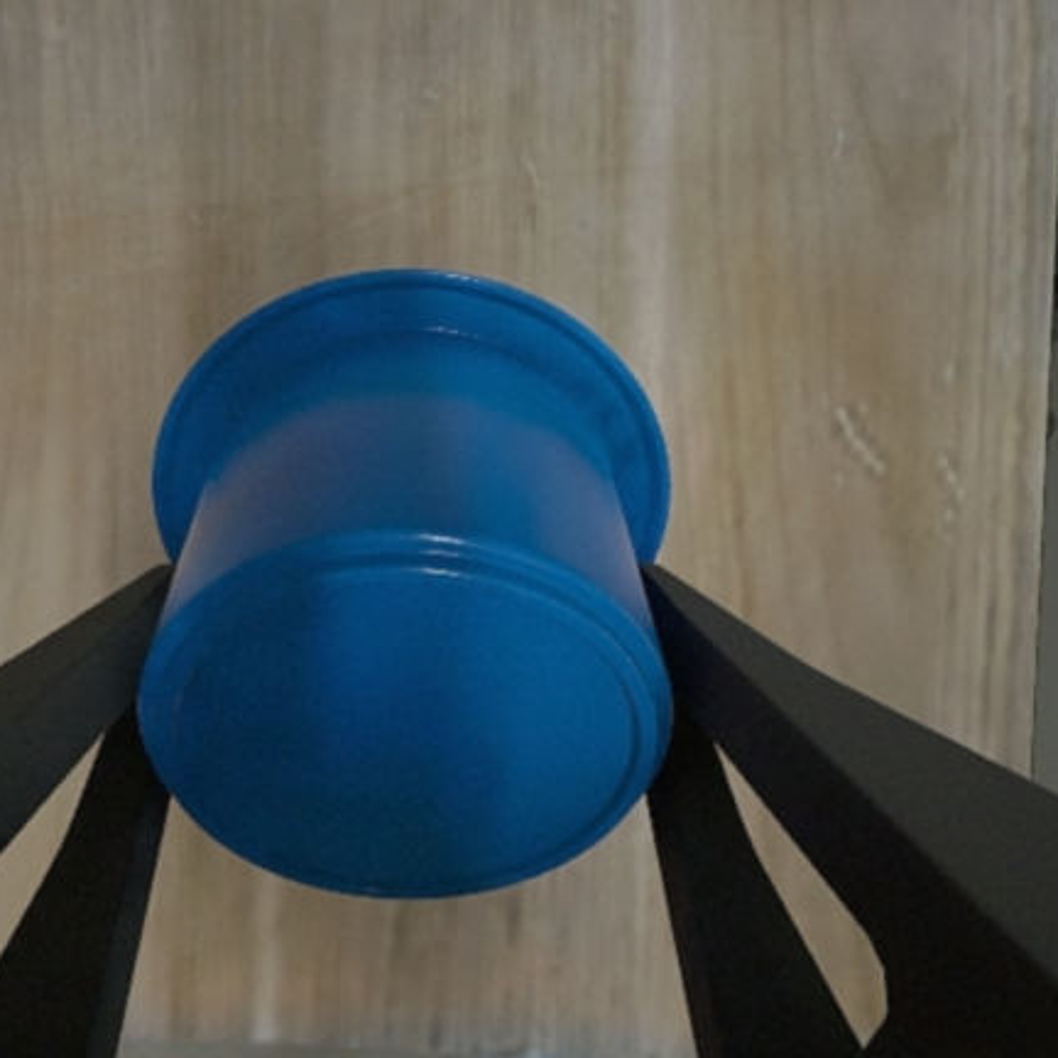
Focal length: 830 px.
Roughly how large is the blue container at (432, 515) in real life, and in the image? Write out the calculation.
Physical size ≈ 8.1 cm
Edges: (405, 269), (405, 898)
Size in pixels = 898 - 269 = 629 px
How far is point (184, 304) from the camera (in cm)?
23.7
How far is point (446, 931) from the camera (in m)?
0.242
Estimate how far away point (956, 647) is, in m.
0.238
